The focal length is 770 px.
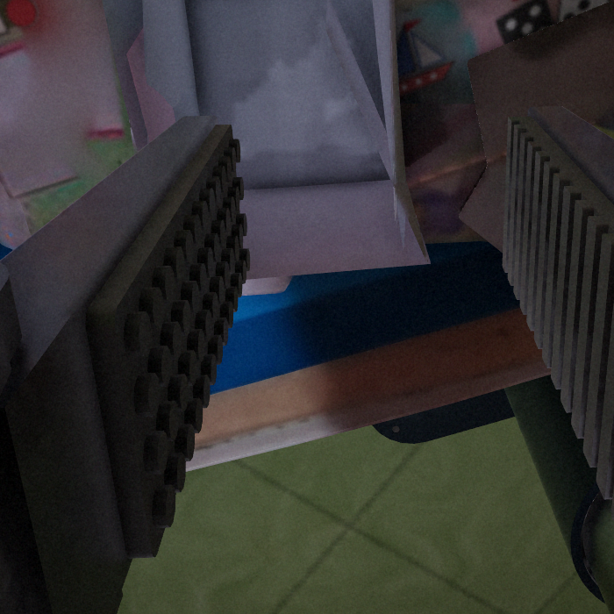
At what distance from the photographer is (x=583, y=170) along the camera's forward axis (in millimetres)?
75

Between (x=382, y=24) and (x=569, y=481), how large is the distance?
1.564 feet

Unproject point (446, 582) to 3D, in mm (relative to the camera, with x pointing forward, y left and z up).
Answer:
(1605, -285, -552)

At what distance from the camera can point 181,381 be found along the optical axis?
68mm

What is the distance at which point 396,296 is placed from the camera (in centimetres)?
21.1

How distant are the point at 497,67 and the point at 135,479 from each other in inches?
5.73

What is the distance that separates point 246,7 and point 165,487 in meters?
0.132

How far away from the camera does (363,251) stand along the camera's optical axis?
14.9cm

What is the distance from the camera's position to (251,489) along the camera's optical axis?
1.521 meters

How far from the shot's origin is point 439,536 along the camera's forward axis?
5.110ft

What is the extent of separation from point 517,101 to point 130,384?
0.476ft

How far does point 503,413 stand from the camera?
3.782ft

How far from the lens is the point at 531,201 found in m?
0.087

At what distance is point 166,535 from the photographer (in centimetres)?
156.9

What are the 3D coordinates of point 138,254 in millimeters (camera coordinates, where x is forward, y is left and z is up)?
(62, 13, 4)

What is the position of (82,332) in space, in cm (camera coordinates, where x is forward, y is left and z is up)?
(5.3, 1.5, -0.2)

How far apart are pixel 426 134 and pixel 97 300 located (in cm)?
14.3
